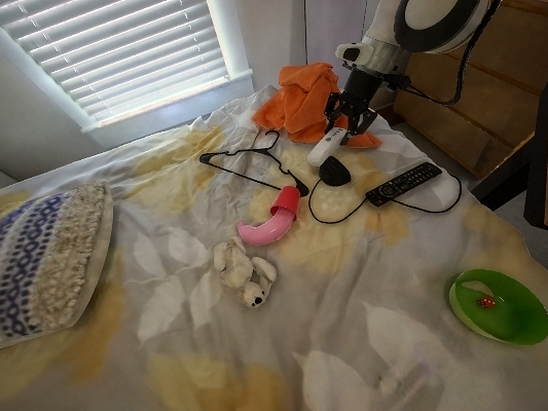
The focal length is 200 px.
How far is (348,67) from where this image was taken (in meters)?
0.52

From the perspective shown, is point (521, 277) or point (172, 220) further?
point (172, 220)

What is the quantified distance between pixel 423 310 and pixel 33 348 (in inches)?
36.80

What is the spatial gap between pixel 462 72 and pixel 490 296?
0.41 metres

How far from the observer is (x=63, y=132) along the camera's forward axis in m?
1.16

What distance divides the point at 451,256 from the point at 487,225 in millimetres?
126

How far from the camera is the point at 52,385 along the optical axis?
425mm

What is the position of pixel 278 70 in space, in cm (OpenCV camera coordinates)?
(1.1, -87.5, 131.1)

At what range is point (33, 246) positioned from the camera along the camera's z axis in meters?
0.50

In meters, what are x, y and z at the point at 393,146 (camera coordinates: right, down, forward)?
(0.355, -0.181, 0.651)

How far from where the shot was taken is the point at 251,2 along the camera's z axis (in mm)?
1006

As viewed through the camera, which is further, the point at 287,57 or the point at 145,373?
the point at 287,57

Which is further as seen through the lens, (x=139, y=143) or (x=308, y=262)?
(x=139, y=143)

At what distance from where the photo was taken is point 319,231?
53.8 cm

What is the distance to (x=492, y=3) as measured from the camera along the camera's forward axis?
0.29m

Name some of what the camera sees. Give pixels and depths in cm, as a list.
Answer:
- white teddy bear (234, 253): 48.9 cm
- white remote control (327, 146): 56.7 cm
- pink curved toy (281, 228): 53.4 cm
- black remote control (417, 176): 57.5 cm

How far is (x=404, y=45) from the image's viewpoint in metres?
0.35

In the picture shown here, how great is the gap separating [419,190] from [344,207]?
8.18 inches
